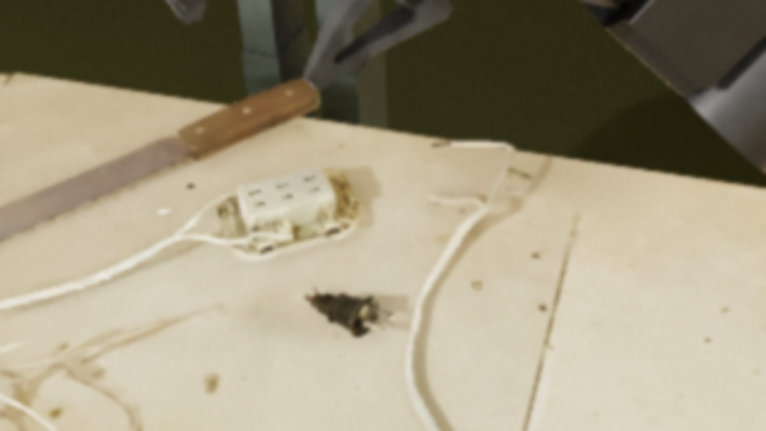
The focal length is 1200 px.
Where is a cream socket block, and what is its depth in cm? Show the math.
Location: (302, 193)
Edge pixels: (224, 230), (353, 194)
Size in the image = sqrt((353 - 224)**2 + (230 - 194)**2) = 134 px
Physical size ~ 10.0 cm
Depth = focal length * physical size / size in the image = 1200 * 10.0 / 134 = 89.6 cm
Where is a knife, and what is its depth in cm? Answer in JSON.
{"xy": [10, 222], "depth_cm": 88.0}
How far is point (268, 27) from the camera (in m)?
1.297
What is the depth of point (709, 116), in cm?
76.1
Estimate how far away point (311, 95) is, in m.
0.968
